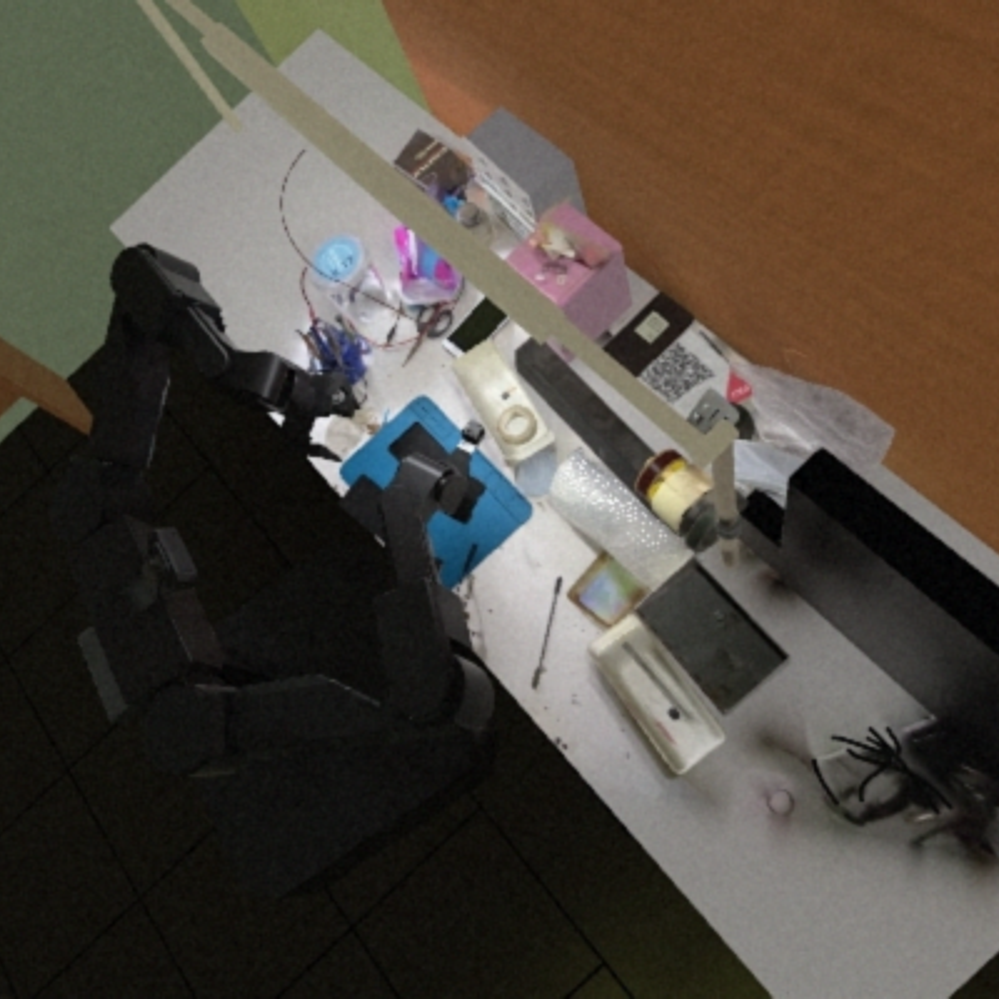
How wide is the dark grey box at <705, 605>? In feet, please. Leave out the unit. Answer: 0.4
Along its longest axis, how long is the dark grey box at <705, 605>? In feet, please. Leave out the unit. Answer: 0.6
